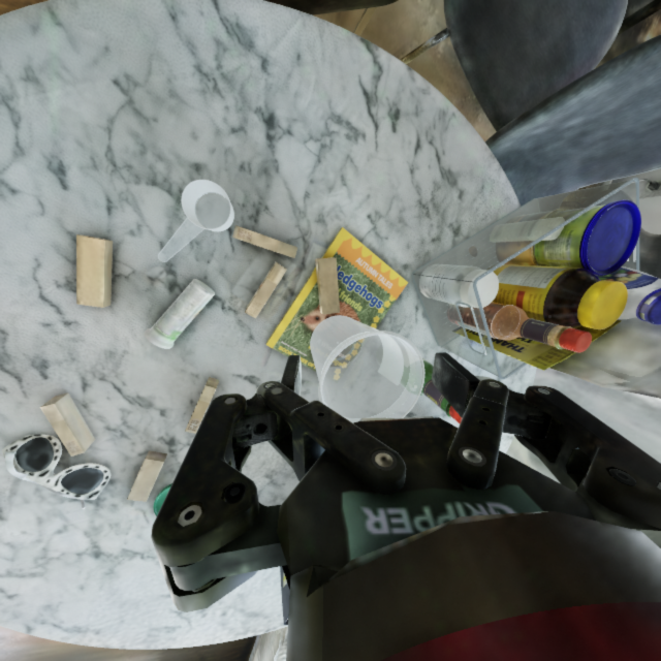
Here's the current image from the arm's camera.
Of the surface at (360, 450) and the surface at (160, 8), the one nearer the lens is the surface at (360, 450).
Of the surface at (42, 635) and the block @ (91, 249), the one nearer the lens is the block @ (91, 249).
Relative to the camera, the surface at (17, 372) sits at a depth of 29.7 centimetres.
